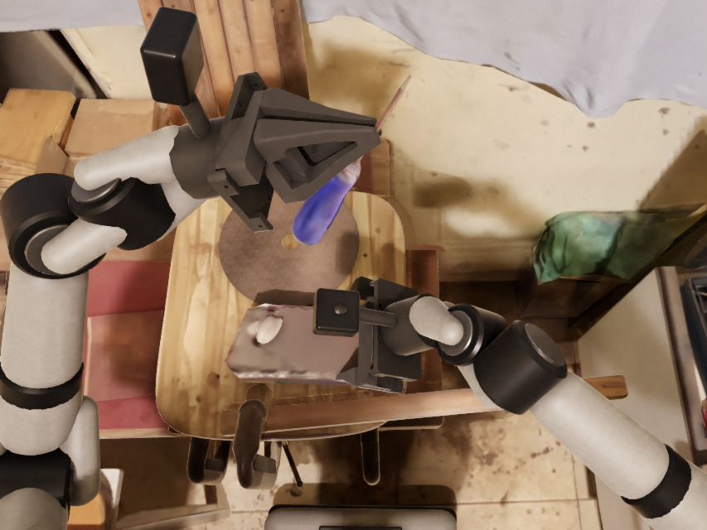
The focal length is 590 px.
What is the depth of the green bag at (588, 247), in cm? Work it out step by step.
True size: about 33.1 cm
Edges: (536, 247), (668, 247)
Apparent size = 668 - 536 = 132 px
Depth = focal length * true size / apparent size = 590 * 33.1 / 132 = 147.9 cm
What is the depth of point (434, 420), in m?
0.888
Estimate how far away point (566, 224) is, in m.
1.453
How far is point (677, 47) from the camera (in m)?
0.684
